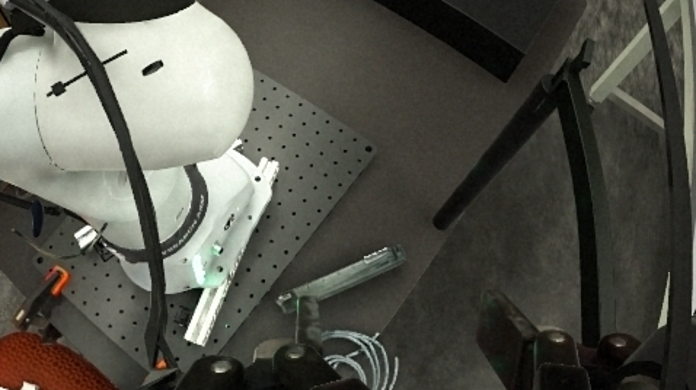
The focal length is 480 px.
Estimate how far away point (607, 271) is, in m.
0.282
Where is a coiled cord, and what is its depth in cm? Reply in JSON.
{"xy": [341, 333], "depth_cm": 61.7}
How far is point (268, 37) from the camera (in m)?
0.774
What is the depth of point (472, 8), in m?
0.703
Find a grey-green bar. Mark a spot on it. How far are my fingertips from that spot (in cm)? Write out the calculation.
Where the fingertips would meet: at (398, 310), depth ≈ 17.0 cm
Grey-green bar: at (385, 264), depth ≈ 62.5 cm
Ahead = object depth - fingertip depth = 62.5 - 17.0 = 45.5 cm
Right of the fingertips ≈ 8.2 cm
Down from the fingertips ≈ -1.2 cm
Total distance = sqrt(ahead^2 + right^2 + down^2) = sqrt(45.5^2 + 8.2^2 + (-1.2)^2) = 46.2 cm
